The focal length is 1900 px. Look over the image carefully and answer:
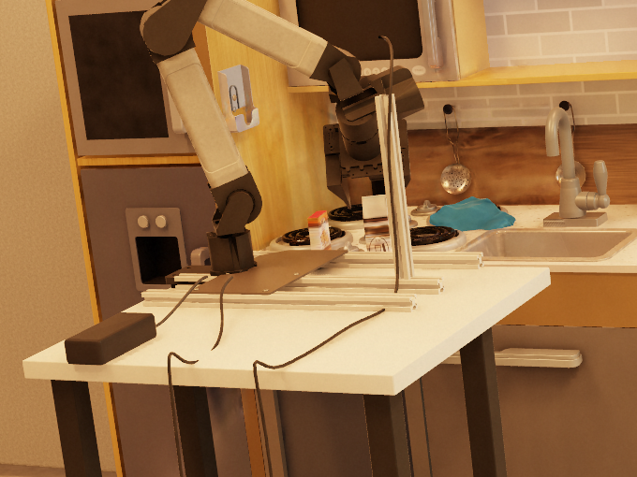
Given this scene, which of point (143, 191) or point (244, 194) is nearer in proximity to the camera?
point (244, 194)

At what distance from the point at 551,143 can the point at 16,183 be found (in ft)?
4.326

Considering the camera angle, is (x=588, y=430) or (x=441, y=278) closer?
(x=441, y=278)

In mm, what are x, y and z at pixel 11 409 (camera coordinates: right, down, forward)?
(-638, 356, 3966)

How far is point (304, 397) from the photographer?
3053 mm

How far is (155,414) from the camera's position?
3.193 meters

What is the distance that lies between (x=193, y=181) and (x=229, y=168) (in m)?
0.373

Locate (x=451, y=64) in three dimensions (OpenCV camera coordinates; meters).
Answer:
(0.211, -0.277, 3.022)

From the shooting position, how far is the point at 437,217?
3071 millimetres

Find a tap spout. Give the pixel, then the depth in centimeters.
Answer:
(560, 117), 293.1 centimeters

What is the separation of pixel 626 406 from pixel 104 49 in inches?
39.57

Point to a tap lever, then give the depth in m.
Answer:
(600,164), 2.956 m

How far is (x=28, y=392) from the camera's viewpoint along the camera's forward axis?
12.902ft

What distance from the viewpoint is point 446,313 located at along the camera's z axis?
2.439 meters

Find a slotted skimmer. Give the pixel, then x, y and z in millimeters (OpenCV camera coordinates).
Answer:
(448,190), at (220, -82, 3225)

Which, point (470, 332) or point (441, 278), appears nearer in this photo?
point (470, 332)

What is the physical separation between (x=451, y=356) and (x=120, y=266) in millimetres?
620

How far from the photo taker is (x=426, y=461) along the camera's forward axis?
2.959 metres

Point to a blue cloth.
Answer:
[459, 220]

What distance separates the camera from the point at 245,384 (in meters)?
2.305

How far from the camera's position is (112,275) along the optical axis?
3163 mm
